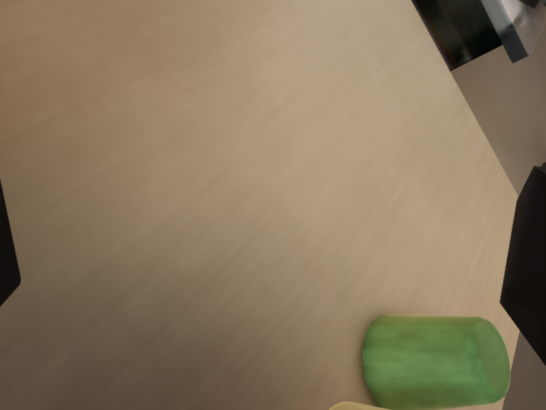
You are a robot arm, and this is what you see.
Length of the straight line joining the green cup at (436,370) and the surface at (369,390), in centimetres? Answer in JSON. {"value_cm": 5.8}
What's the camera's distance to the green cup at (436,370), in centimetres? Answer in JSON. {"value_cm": 32.7}
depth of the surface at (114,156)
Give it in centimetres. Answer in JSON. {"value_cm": 27.2}
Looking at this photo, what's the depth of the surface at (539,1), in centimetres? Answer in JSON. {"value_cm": 105.3}
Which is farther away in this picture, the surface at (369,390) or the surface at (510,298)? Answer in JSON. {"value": "surface at (369,390)"}
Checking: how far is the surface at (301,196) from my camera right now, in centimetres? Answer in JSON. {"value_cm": 37.0}
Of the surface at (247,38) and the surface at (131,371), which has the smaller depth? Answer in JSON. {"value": "surface at (131,371)"}
